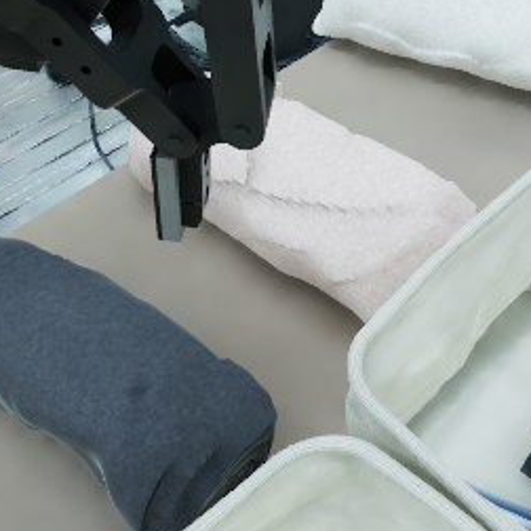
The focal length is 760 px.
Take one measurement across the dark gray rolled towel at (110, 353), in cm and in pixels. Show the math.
Physical size ≈ 8.4 cm
Opposite edges: (42, 431), (153, 305)
Size in pixels = sqrt((153 - 42)^2 + (431 - 305)^2) = 168 px
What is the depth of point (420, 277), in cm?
32.5
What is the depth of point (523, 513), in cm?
37.2
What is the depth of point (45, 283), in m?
0.40
